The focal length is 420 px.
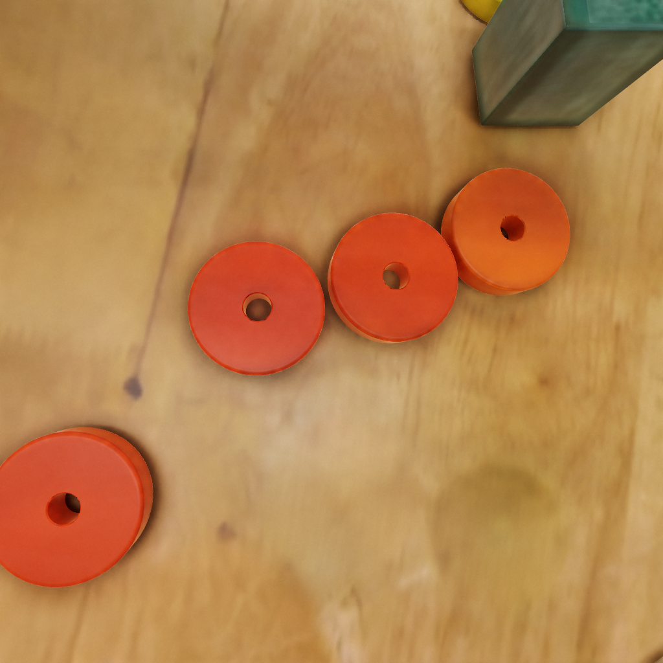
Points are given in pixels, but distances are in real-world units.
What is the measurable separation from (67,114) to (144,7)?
4.0cm

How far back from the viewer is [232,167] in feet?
0.41

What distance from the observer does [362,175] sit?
129 mm

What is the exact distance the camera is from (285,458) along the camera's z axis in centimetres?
11.9

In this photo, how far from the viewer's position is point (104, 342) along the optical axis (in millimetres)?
115

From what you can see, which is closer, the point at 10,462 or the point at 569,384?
the point at 10,462

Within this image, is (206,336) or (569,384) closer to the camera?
(206,336)

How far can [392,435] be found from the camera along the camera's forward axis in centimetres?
12.3

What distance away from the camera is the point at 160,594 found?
0.11m

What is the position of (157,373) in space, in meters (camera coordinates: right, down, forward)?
(-0.048, 0.012, 0.116)

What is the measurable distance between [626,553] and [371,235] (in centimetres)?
12.5

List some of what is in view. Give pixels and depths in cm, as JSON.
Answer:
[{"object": "red disc", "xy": [37, 553], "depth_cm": 10.0}, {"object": "orange disc", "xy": [485, 213], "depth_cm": 12.2}]

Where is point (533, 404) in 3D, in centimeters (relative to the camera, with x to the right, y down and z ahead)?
(6.2, 2.3, 12.9)

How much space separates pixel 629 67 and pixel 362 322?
0.10 metres

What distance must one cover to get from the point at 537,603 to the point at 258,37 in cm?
19.0

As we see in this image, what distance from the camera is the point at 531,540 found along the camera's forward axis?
4.94 inches

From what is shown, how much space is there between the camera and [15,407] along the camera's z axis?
111 millimetres
